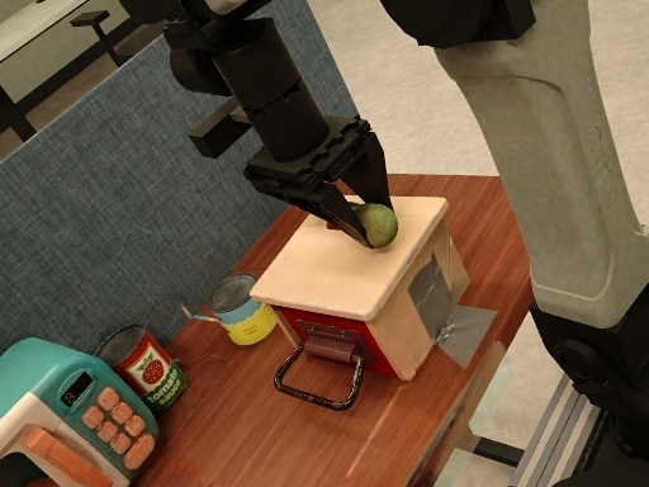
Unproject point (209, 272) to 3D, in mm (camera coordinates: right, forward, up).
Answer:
(-149, 902, -37)

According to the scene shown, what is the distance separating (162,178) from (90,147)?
0.326 feet

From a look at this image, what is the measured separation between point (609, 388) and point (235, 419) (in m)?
0.39

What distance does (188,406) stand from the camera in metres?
0.75

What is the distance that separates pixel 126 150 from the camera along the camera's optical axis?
798mm

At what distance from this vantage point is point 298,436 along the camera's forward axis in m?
0.65

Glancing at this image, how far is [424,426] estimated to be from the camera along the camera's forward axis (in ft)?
1.97

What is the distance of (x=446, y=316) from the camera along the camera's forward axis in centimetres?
67.8

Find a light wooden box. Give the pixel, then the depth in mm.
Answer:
[426,302], 649 mm

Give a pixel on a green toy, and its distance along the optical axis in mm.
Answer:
[382, 217], 601 mm

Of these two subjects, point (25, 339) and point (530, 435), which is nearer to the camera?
point (25, 339)

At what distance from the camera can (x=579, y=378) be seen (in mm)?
453

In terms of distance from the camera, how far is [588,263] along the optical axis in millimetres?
393

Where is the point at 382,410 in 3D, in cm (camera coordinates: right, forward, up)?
(5.3, 63.3, -15.2)

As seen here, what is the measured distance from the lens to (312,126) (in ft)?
1.87

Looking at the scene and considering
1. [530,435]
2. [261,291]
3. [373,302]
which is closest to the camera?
[373,302]

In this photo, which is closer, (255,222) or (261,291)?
(261,291)

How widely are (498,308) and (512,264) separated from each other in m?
0.06

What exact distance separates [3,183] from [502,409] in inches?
41.66
